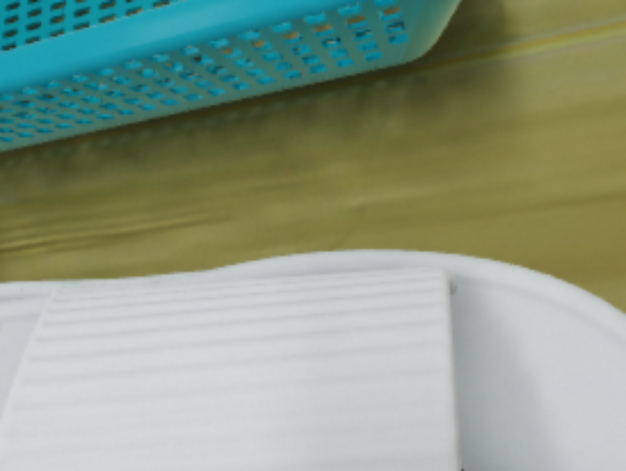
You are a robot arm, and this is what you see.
Checking: how far is pixel 154,289 from my camera right now? Approx. 11.3 centimeters.
I'd like to know the distance between pixel 154,289 and pixel 83,101. Approx. 13.6 centimeters.
need distance pixel 42,414 to pixel 442,293 Approx. 6.4 centimeters.
Estimate the camera's range to pixel 442,293. Approx. 10.6 centimeters.
Work out which of pixel 426,469 and pixel 263,3 is closer to the camera. Pixel 426,469.
what is distance of pixel 421,353 to the camera Approx. 9.7 centimeters.
